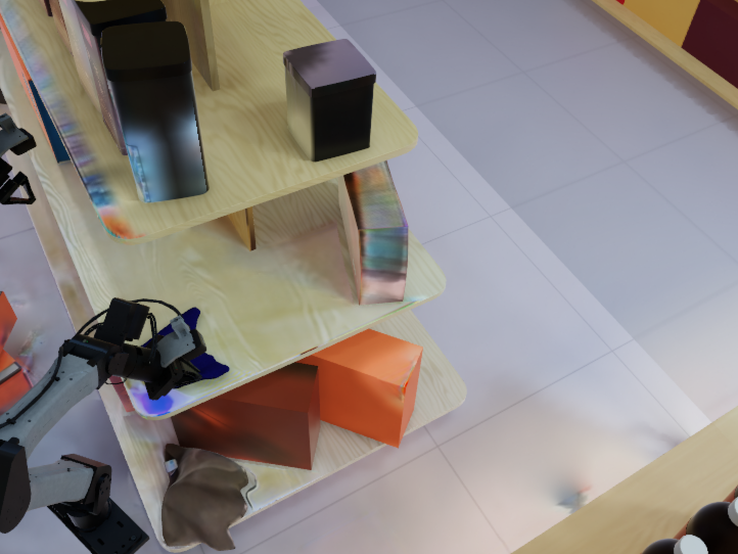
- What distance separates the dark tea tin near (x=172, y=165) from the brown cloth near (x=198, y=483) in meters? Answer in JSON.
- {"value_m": 0.77}
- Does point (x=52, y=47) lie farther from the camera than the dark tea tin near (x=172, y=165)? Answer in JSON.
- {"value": true}
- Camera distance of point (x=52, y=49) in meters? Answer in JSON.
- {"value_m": 1.53}
